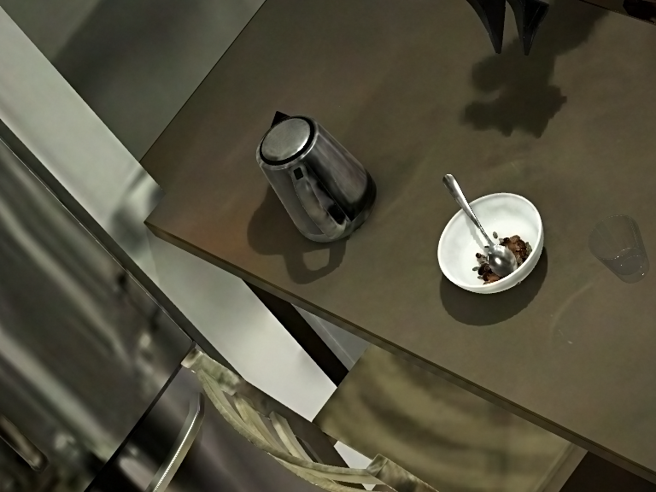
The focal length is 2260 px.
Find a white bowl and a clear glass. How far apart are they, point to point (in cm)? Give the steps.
White bowl: at (509, 214), depth ≈ 333.0 cm
Clear glass: at (623, 248), depth ≈ 321.6 cm
Gap across the image ≈ 16.2 cm
Depth gap = 333.0 - 321.6 = 11.4 cm
Straight-line distance = sqrt(gap across the image^2 + depth gap^2) = sqrt(16.2^2 + 11.4^2) = 19.8 cm
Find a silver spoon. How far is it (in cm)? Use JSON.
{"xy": [506, 264], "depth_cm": 329.1}
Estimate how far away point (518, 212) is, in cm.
331.8
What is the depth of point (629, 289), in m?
3.202
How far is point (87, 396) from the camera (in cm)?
368.3
